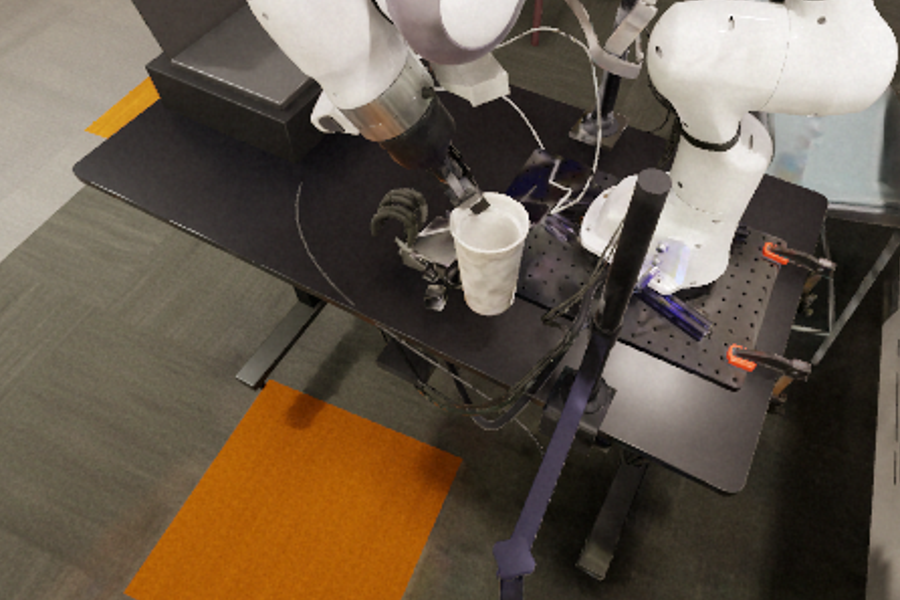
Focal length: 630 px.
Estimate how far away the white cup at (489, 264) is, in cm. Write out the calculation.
Actual span ≈ 15.8 cm
Edge pixels: (489, 192), (489, 314)
Span in pixels = 314 - 192 = 122 px
Depth = focal length · actual span / span in pixels = 630 · 15.8 / 122 = 81.6 cm
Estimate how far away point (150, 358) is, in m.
1.848
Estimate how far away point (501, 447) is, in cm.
172.4
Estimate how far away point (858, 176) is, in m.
1.498
